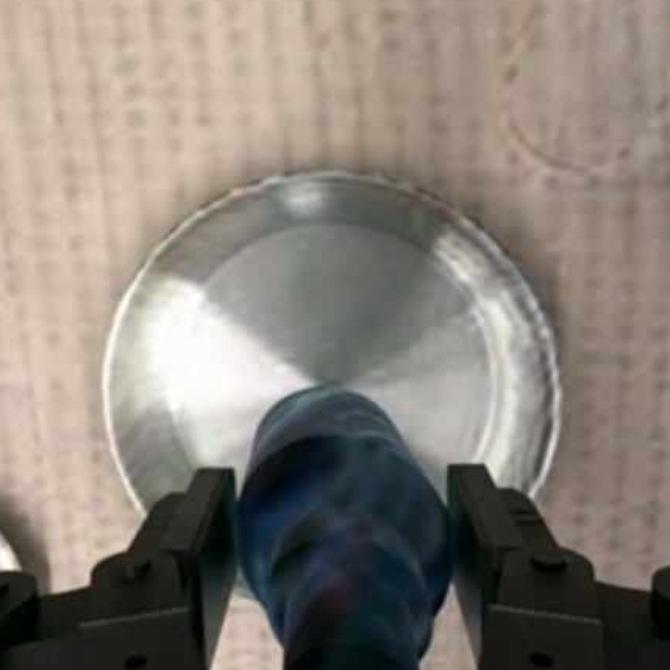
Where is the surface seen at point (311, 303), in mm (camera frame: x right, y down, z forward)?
(-8, -10, 253)

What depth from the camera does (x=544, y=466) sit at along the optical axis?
24.4cm

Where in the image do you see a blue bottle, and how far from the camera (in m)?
(295, 498), 0.131 m

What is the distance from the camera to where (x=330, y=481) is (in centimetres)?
13.1

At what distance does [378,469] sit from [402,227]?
0.125 metres

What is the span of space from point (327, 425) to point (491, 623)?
71 millimetres

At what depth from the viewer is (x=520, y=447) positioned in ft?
0.824

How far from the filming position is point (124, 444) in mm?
249

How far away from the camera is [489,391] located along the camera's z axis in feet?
0.844

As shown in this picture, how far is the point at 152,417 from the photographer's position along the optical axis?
258 millimetres

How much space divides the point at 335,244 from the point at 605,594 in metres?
0.158

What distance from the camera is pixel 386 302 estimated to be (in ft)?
0.826

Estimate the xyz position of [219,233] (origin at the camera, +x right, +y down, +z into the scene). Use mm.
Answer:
(-36, -32, 242)

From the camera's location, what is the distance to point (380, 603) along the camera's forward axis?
10.4cm

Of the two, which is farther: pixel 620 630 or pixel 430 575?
pixel 430 575

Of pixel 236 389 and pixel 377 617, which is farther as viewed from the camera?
pixel 236 389

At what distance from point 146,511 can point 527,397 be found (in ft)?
0.418

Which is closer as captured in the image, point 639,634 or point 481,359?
point 639,634
